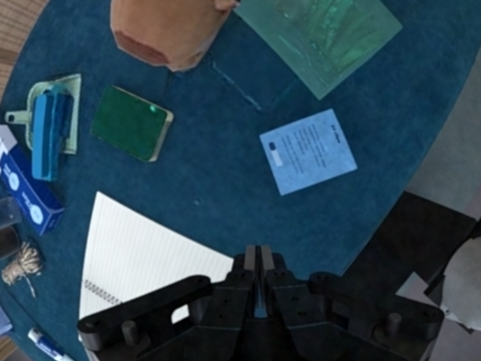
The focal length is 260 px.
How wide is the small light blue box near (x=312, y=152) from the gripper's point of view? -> 0.089 m
